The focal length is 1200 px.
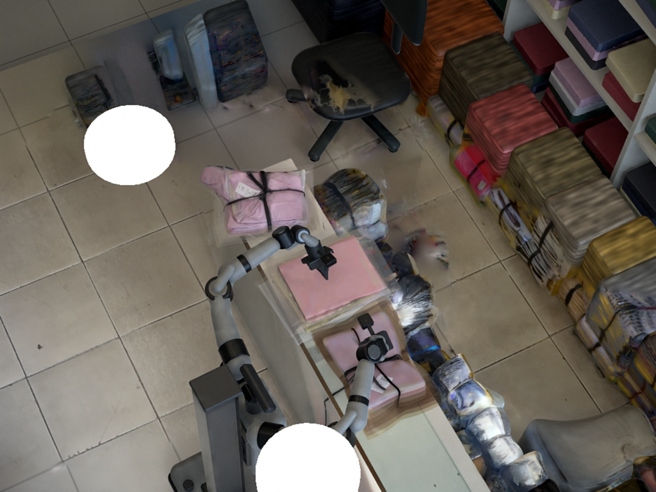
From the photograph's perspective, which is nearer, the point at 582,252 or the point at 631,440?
the point at 631,440

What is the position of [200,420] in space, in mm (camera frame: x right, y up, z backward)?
(-400, -546, -3765)

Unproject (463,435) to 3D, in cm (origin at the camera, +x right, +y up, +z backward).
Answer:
(48.3, -67.8, -429.2)

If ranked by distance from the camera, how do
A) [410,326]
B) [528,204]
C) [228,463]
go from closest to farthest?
1. [228,463]
2. [410,326]
3. [528,204]

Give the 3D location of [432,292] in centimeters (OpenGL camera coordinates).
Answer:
(40.0, -17.7, -459.6)

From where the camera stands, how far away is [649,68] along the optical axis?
4845mm

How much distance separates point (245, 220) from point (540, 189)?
1.326 m

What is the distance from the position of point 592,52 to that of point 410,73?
977mm

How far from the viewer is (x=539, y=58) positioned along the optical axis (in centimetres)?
550.1

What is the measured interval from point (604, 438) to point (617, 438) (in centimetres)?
4.7

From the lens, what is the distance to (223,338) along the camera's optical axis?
3874 mm

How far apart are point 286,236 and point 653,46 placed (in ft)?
6.184

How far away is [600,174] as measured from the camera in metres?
5.012

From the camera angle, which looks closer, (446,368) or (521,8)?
(446,368)

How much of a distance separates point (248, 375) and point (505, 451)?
104.6cm

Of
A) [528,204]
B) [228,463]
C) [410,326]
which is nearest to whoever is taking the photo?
[228,463]

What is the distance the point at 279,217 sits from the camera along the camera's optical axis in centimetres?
439.5

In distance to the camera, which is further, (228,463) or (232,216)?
(232,216)

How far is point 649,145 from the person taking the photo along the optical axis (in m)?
4.869

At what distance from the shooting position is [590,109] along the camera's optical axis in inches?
209.93

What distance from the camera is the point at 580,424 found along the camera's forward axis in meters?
4.506

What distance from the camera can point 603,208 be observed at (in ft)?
16.076

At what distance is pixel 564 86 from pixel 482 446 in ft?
6.036
